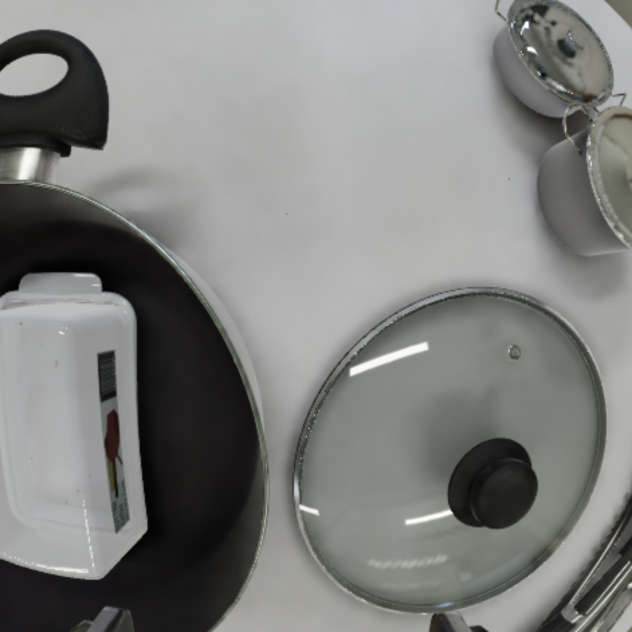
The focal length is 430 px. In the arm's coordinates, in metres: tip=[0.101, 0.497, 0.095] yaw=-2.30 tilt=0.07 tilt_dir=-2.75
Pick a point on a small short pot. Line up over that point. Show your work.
Small short pot: at (545, 95)
Where the gripper would land: (273, 452)
Error right in the image ≈ 0.191 m
Error up in the image ≈ 0.243 m
Image right, in the arm's axes = (cos(yaw), sin(yaw)) = (cos(-2.30), sin(-2.30)) = (-0.666, -0.746)
Image up, in the arm's axes = (-sin(yaw), cos(yaw)) = (0.746, -0.666)
Move = error right · image right + error up · image up = 0.191 · (-0.666, -0.746) + 0.243 · (0.746, -0.666) = (0.054, -0.304) m
New position = tip + move = (0.101, 0.497) + (0.054, -0.304) = (0.155, 0.193) m
Length of the move = √(0.054² + (-0.304)²) = 0.309 m
Lined up already (within 0.02 m)? 0.309 ≥ 0.02, so no
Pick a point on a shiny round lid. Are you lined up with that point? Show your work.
Shiny round lid: at (540, 38)
Where the gripper would land: (273, 452)
Error right in the image ≈ 0.183 m
Error up in the image ≈ 0.280 m
Image right, in the arm's axes = (cos(yaw), sin(yaw)) = (cos(-2.30), sin(-2.30)) = (-0.666, -0.746)
Image up, in the arm's axes = (-sin(yaw), cos(yaw)) = (0.746, -0.666)
Move = error right · image right + error up · image up = 0.183 · (-0.666, -0.746) + 0.280 · (0.746, -0.666) = (0.087, -0.323) m
New position = tip + move = (0.101, 0.497) + (0.087, -0.323) = (0.188, 0.174) m
Length of the move = √(0.087² + (-0.323)²) = 0.335 m
Lined up (within 0.02 m)? 0.335 ≥ 0.02, so no
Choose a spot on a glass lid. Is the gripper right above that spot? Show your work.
Glass lid: at (444, 514)
Where the gripper would land: (273, 452)
Error right in the image ≈ 0.106 m
Error up in the image ≈ -0.037 m
Image right, in the arm's axes = (cos(yaw), sin(yaw)) = (cos(-2.30), sin(-2.30)) = (-0.666, -0.746)
Image up, in the arm's axes = (-sin(yaw), cos(yaw)) = (0.746, -0.666)
Move = error right · image right + error up · image up = 0.106 · (-0.666, -0.746) + (-0.037) · (0.746, -0.666) = (-0.098, -0.054) m
New position = tip + move = (0.101, 0.497) + (-0.098, -0.054) = (0.003, 0.443) m
Length of the move = √((-0.098)² + (-0.054)²) = 0.112 m
Lined up (within 0.02 m)? 0.112 ≥ 0.02, so no
